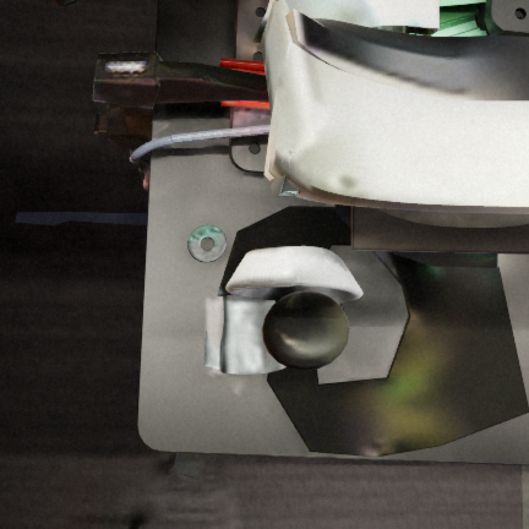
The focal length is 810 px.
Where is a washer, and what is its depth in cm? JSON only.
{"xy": [218, 238], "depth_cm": 43.8}
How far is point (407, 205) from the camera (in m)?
0.213
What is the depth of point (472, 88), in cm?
24.1
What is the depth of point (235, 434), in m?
0.431
